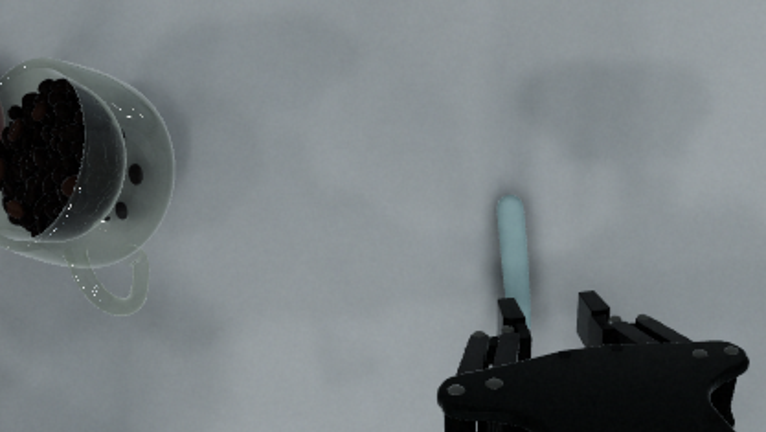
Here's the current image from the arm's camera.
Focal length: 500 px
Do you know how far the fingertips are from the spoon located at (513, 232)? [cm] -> 4.7 centimeters
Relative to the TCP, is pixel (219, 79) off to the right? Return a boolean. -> false
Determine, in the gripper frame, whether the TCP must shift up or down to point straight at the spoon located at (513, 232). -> up
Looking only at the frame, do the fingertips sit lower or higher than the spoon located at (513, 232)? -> lower
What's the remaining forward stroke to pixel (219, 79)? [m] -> 0.073 meters
